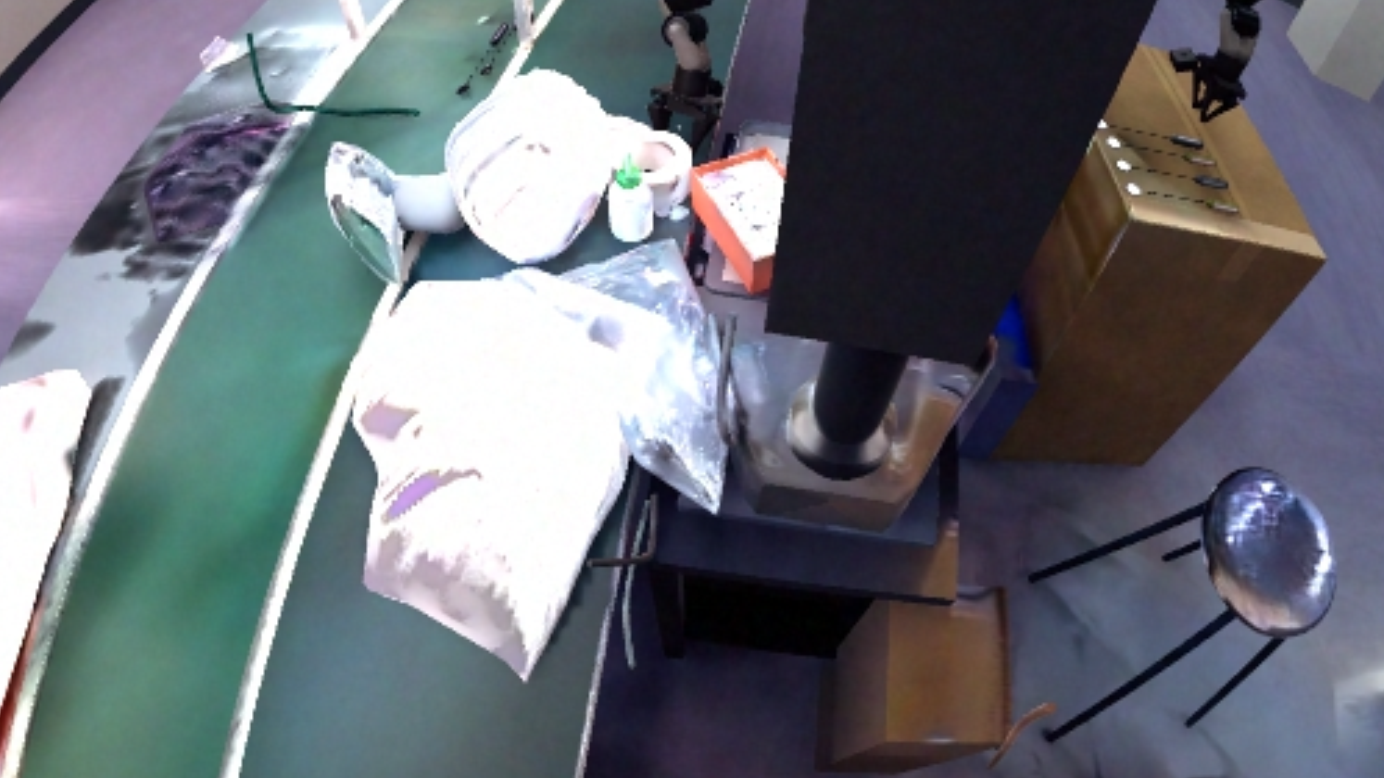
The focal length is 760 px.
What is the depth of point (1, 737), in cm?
62.3
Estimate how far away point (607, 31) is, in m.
1.354
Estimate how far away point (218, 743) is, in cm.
68.8
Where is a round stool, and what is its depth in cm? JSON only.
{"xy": [1265, 568], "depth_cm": 100.2}
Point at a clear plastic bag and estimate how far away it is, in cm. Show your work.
Location: (676, 382)
Endpoints: (617, 402), (713, 364)
Apparent size = √((713 − 617)² + (402 − 364)²) = 103 px
Real size ≈ 13.0 cm
Depth = focal length × real size / apparent size = 760 × 13.0 / 103 = 95.9 cm
